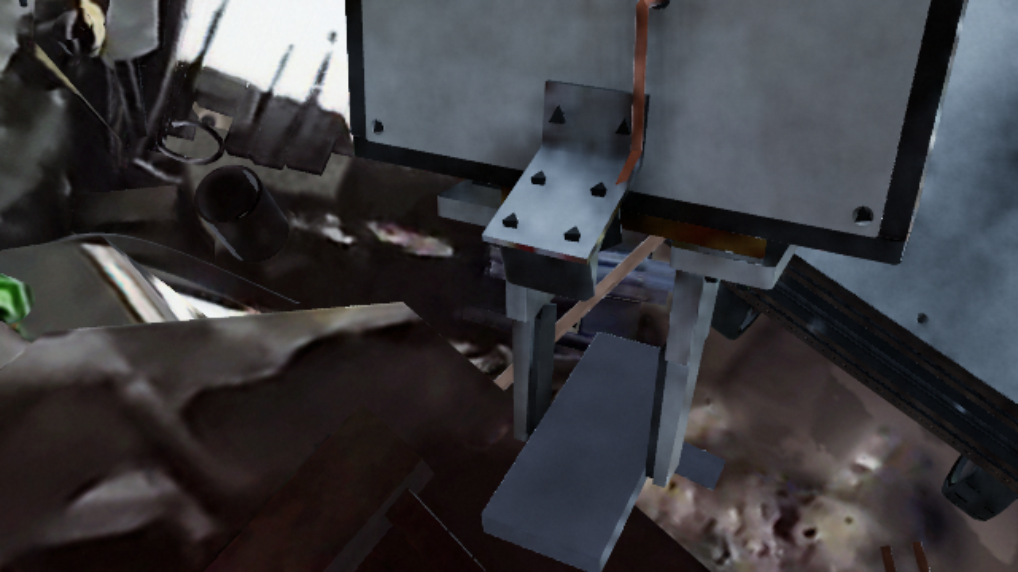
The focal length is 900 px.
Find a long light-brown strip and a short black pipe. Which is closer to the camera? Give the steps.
Long light-brown strip: at (560, 328), depth ≈ 58.3 cm
Short black pipe: at (223, 218), depth ≈ 121.9 cm
Comparison: 58.3 < 121.9
Closer: long light-brown strip
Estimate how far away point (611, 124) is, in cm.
22.2
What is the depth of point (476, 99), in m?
0.239
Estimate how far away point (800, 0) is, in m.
0.194
